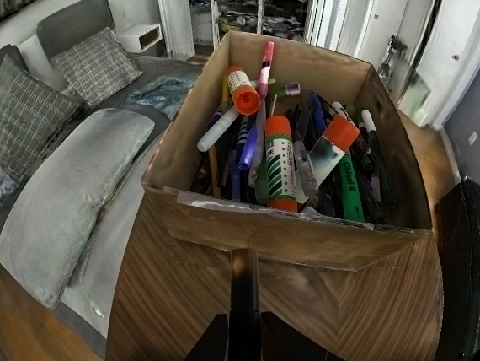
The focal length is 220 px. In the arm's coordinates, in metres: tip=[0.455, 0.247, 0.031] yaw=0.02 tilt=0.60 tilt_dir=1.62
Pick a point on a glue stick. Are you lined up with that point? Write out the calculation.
Glue stick: at (287, 197)
Where the gripper would land if lowered vertically: (229, 310)
Gap right in the image ≈ 0.047 m
Gap up in the image ≈ 0.086 m
Image right, in the arm's axes = (cos(yaw), sin(yaw)) = (cos(0.02), sin(0.02)) = (1.000, 0.020)
Image up, in the arm's axes = (-sin(yaw), cos(yaw)) = (-0.020, 1.000)
Move = gap right × image right + gap up × image up = 0.047 × (1.000, 0.020) + 0.086 × (-0.020, 1.000) = (0.045, 0.087) m
Goal = tip + move = (0.455, 0.247) + (0.045, 0.087) = (0.500, 0.334) m
Distance to move = √(0.045² + 0.087²) = 0.098 m
Lined up (within 0.02 m)? 0.098 ≥ 0.02, so no
